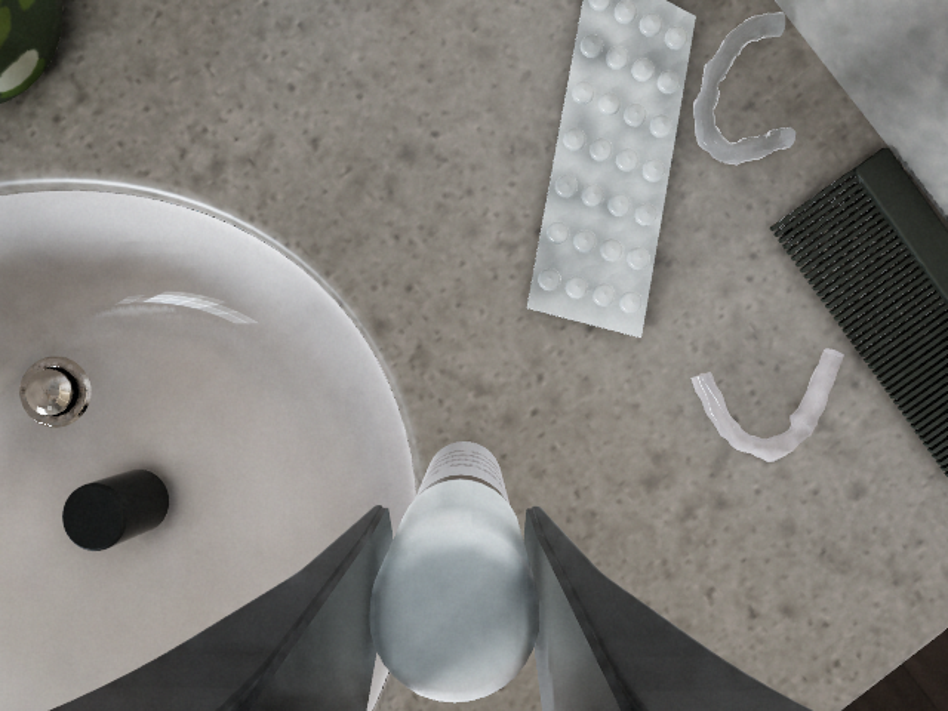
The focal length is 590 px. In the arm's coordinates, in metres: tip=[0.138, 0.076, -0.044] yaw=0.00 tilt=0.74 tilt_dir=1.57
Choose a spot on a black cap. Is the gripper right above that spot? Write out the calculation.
Black cap: pixel (99, 504)
Where the gripper would land: (456, 492)
Gap right in the image ≈ -0.222 m
Gap up in the image ≈ -0.055 m
Image right, in the arm's axes = (cos(yaw), sin(yaw)) = (cos(0.00), sin(0.00)) = (1.000, 0.000)
Image up, in the arm's axes = (-sin(yaw), cos(yaw)) = (0.000, 1.000)
Move = gap right · image right + gap up · image up = -0.222 · (1.000, 0.000) + (-0.055) · (0.000, 1.000) = (-0.222, -0.055) m
Target = tip + move = (0.138, 0.076) + (-0.222, -0.055) = (-0.084, 0.021) m
Length of the move = √((-0.222)² + (-0.055)²) = 0.229 m
Lined up (within 0.02 m)? 0.229 ≥ 0.02, so no
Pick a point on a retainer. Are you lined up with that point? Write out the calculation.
Retainer: pixel (784, 440)
Where the gripper would land: (456, 492)
Gap right in the image ≈ 0.134 m
Gap up in the image ≈ -0.003 m
Image right, in the arm's axes = (cos(yaw), sin(yaw)) = (cos(0.00), sin(0.00)) = (1.000, 0.000)
Image up, in the arm's axes = (-sin(yaw), cos(yaw)) = (0.000, 1.000)
Move = gap right · image right + gap up · image up = 0.134 · (1.000, 0.000) + (-0.003) · (0.000, 1.000) = (0.134, -0.003) m
Target = tip + move = (0.138, 0.076) + (0.134, -0.003) = (0.272, 0.073) m
Length of the move = √(0.134² + (-0.003)²) = 0.134 m
Lined up (within 0.02 m)? 0.134 ≥ 0.02, so no
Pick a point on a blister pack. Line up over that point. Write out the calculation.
Blister pack: pixel (618, 254)
Where the gripper would land: (456, 492)
Gap right in the image ≈ 0.065 m
Gap up in the image ≈ 0.077 m
Image right, in the arm's axes = (cos(yaw), sin(yaw)) = (cos(0.00), sin(0.00)) = (1.000, 0.000)
Image up, in the arm's axes = (-sin(yaw), cos(yaw)) = (0.000, 1.000)
Move = gap right · image right + gap up · image up = 0.065 · (1.000, 0.000) + 0.077 · (0.000, 1.000) = (0.065, 0.077) m
Target = tip + move = (0.138, 0.076) + (0.065, 0.077) = (0.203, 0.153) m
Length of the move = √(0.065² + 0.077²) = 0.101 m
Lined up before moving (within 0.02 m)? 0.101 ≥ 0.02, so no
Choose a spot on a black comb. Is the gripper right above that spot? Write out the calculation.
Black comb: pixel (899, 206)
Where the gripper would land: (456, 492)
Gap right in the image ≈ 0.186 m
Gap up in the image ≈ 0.097 m
Image right, in the arm's axes = (cos(yaw), sin(yaw)) = (cos(0.00), sin(0.00)) = (1.000, 0.000)
Image up, in the arm's axes = (-sin(yaw), cos(yaw)) = (0.000, 1.000)
Move = gap right · image right + gap up · image up = 0.186 · (1.000, 0.000) + 0.097 · (0.000, 1.000) = (0.186, 0.097) m
Target = tip + move = (0.138, 0.076) + (0.186, 0.097) = (0.324, 0.173) m
Length of the move = √(0.186² + 0.097²) = 0.210 m
Lined up (within 0.02 m)? 0.210 ≥ 0.02, so no
